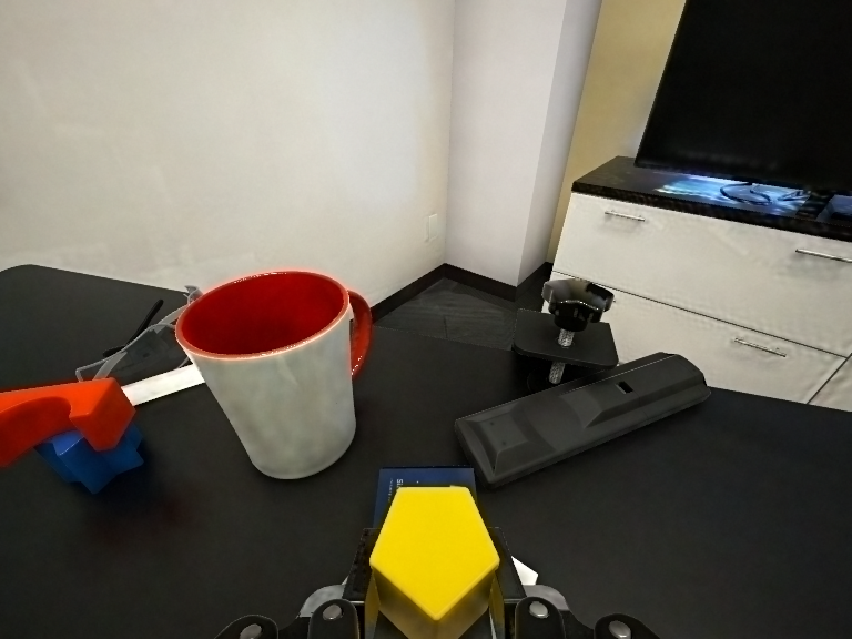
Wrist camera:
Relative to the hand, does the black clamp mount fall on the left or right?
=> right
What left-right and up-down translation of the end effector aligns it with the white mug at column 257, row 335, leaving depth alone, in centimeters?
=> 11.7 centimetres to the left; 8.1 centimetres up
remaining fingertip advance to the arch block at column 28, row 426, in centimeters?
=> around 6.1 centimetres
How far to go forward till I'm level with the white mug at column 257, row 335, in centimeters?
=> around 10.4 centimetres
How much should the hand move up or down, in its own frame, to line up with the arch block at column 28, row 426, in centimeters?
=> 3.2 centimetres up
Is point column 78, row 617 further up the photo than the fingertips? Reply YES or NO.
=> NO
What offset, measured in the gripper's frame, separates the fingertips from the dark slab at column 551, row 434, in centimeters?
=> 8.2 centimetres to the right; 1.5 centimetres up; 10.2 centimetres forward
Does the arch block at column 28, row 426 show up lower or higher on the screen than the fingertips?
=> higher
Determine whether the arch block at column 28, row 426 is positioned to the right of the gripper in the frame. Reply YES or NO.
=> NO
